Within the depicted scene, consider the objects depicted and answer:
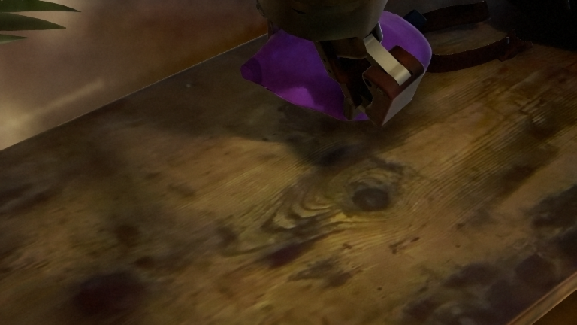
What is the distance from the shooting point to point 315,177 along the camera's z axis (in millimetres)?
663

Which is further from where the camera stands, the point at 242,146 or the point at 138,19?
the point at 138,19

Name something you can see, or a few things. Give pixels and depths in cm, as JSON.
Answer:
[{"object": "green potted plant", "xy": [33, 5], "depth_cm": 39.0}]

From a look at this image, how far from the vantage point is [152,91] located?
2.474 ft

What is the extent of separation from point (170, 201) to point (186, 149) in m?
0.060

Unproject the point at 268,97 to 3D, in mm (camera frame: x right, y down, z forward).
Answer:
(-15, -50, 744)

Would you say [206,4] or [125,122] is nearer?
[125,122]

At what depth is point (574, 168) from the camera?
66.6cm

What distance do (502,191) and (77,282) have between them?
284mm

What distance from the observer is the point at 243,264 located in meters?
0.595

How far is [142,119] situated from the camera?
72.3 centimetres

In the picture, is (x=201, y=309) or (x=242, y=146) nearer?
(x=201, y=309)

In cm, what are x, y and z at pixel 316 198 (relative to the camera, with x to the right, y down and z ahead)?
(1.9, 2.4, 64.5)

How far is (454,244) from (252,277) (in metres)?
0.129

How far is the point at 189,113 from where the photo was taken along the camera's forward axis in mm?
728

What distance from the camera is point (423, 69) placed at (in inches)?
20.92

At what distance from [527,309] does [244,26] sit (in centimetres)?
38.6

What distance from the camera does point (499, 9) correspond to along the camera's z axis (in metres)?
0.851
